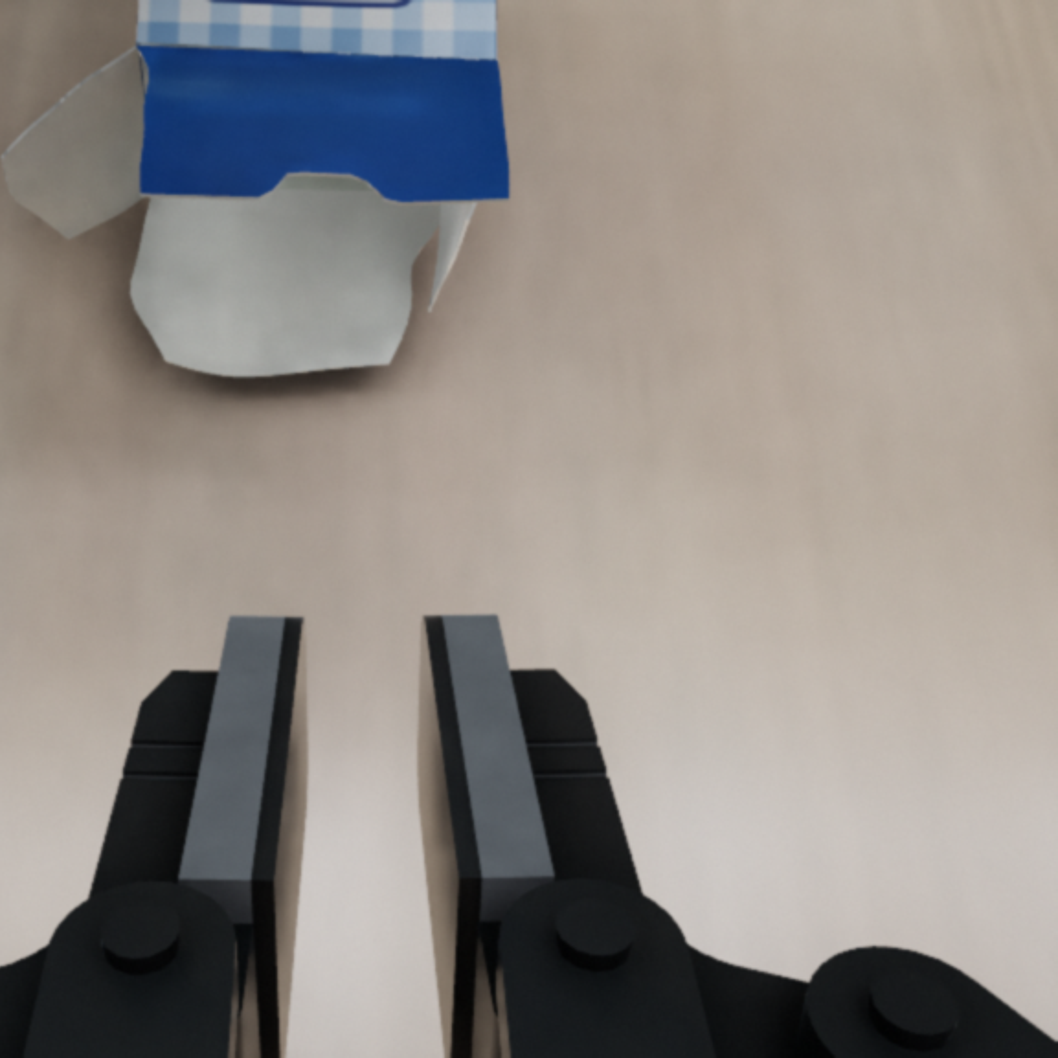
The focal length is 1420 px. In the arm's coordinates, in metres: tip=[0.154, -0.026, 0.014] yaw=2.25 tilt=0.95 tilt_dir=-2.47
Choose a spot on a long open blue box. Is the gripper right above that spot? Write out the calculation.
Long open blue box: at (258, 175)
Going straight down, the gripper lands at: (351, 930)
Gap right in the image ≈ -0.013 m
Gap up in the image ≈ 0.088 m
Image right, in the arm's axes = (cos(yaw), sin(yaw)) = (cos(2.25), sin(2.25)) = (-0.628, 0.778)
Image up, in the arm's axes = (-sin(yaw), cos(yaw)) = (-0.778, -0.628)
Move = gap right × image right + gap up × image up = -0.013 × (-0.628, 0.778) + 0.088 × (-0.778, -0.628) = (-0.060, -0.065) m
Goal = tip + move = (0.154, -0.026) + (-0.060, -0.065) = (0.094, -0.091) m
Distance to move = √((-0.060)² + (-0.065)²) = 0.088 m
Lined up (within 0.02 m)? 0.088 ≥ 0.02, so no
